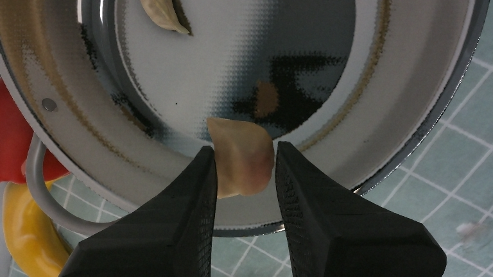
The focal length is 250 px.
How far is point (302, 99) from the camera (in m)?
0.211
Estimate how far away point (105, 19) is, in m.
0.210
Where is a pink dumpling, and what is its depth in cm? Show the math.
Position in the image: (244, 149)
Opposite edges: (238, 120), (248, 196)
Size in the image = sqrt((248 - 238)**2 + (196 - 120)**2) = 77 px
Real size ~ 3.4 cm
Distance = focal length * real size / size in the image = 250 * 3.4 / 77 = 11.0 cm
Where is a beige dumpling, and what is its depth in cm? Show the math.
Position in the image: (166, 13)
Opposite edges: (154, 22), (174, 11)
Size in the image = sqrt((174 - 154)**2 + (22 - 11)**2) = 23 px
Real size ~ 1.8 cm
Distance = focal length * real size / size in the image = 250 * 1.8 / 23 = 19.6 cm
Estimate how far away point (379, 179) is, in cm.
14.6
